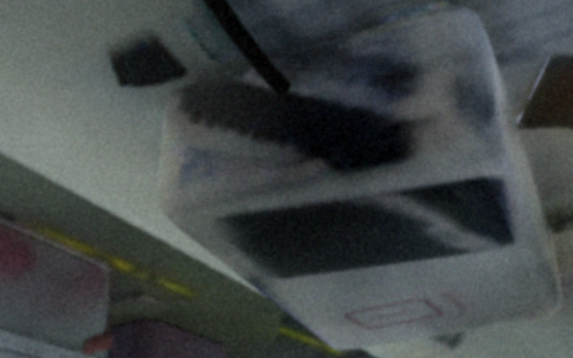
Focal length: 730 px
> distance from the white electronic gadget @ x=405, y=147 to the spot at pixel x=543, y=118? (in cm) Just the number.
6.1
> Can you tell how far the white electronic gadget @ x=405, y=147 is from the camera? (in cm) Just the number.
12.7
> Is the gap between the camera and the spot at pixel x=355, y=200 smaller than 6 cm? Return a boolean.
false
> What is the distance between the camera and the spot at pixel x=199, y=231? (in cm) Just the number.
15.4
